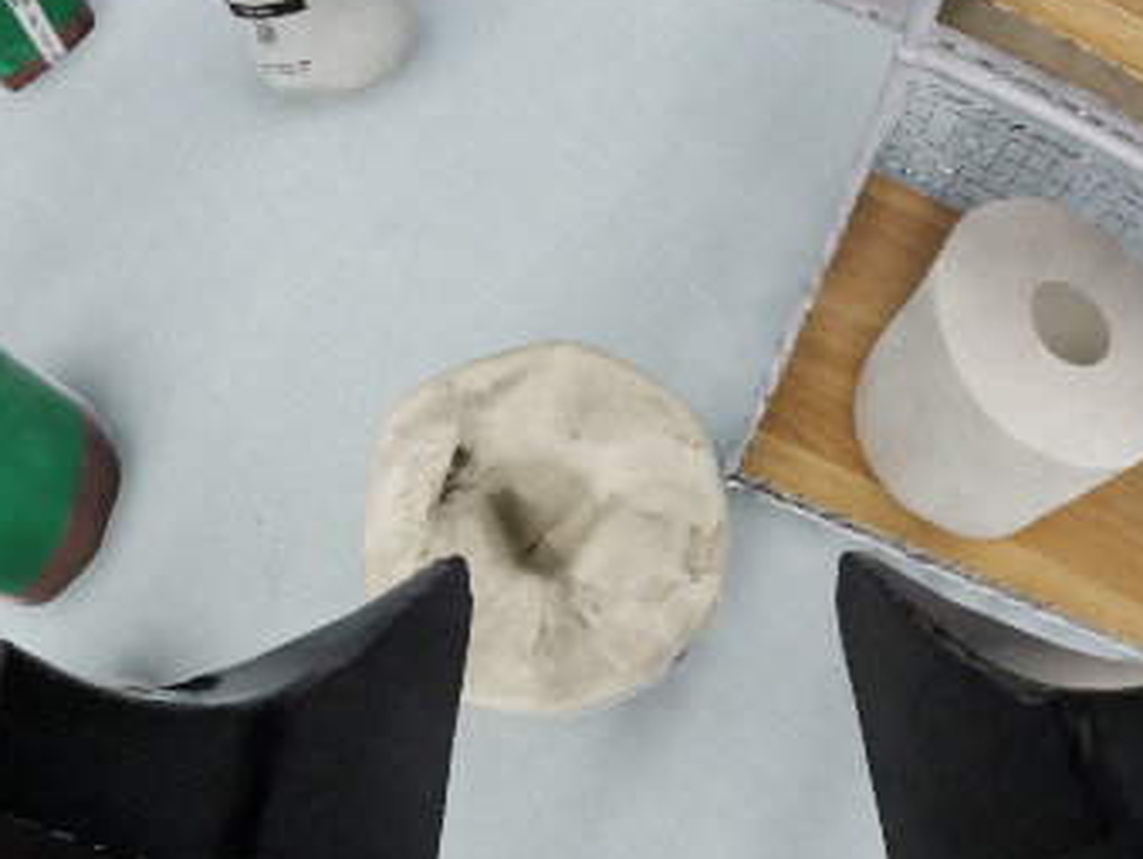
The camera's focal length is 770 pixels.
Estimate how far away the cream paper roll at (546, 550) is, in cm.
22.4
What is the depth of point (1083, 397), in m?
0.243
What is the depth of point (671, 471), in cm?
22.3
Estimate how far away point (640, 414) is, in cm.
22.6
